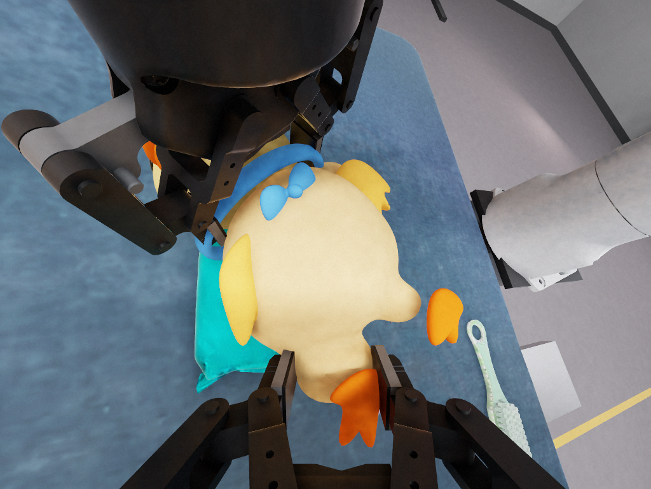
Query: How far would I have to move to get from the yellow duck toy @ (318, 220) to the light green brush @ (510, 414) in a straight line in cm? A rough figure will do.
Result: 34cm
Query: which is deeper the light green brush @ (510, 414) or the yellow duck toy @ (318, 220)
Result: the light green brush
Query: How far away from the viewer does the point at (232, 307) sit in cm? A rough figure will do.
Result: 12cm
Query: The point at (641, 219) and the point at (362, 349): distance in cm? A rough figure will do.
Result: 37cm
Query: depth of the point at (306, 360)
Give it in cm. A rough figure will do.
Result: 14cm
Query: Does the point at (365, 49) or the point at (213, 161) sit farther from the camera?
Result: the point at (365, 49)
Query: Checking: how far is the point at (368, 414) from my camera right now in cm? A rough figure will do.
Result: 12cm
Query: What depth would a depth sensor at the camera report for the point at (641, 219) in cm? A rough figure will do.
Result: 28cm
